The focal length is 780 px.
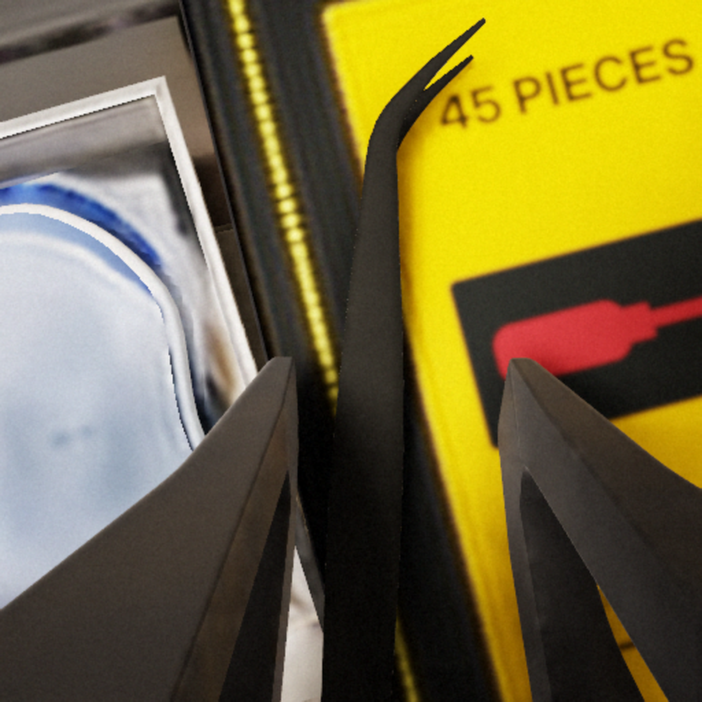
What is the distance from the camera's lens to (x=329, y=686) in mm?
107

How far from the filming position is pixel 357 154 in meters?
0.115

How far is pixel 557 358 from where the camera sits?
0.114 meters

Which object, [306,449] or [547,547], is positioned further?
[306,449]

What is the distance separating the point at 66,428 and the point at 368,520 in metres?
0.051

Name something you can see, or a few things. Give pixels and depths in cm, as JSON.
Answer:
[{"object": "black tweezers", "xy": [365, 429], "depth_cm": 10.4}]

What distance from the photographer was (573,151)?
0.116 metres

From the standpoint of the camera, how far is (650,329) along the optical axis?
0.374 ft

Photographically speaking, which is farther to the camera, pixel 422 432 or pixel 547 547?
pixel 422 432

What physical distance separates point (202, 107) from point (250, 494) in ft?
0.364

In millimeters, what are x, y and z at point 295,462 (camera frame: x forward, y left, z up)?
(103, 7, -15)

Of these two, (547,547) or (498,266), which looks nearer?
(547,547)

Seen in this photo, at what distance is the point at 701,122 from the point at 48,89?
12.1 centimetres

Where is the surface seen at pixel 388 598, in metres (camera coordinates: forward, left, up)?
(0.106, -0.005, -0.034)

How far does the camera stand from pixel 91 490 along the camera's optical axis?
0.399 feet

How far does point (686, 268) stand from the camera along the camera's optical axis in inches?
4.51

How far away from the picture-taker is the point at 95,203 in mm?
137

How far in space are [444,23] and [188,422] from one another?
7.4 centimetres
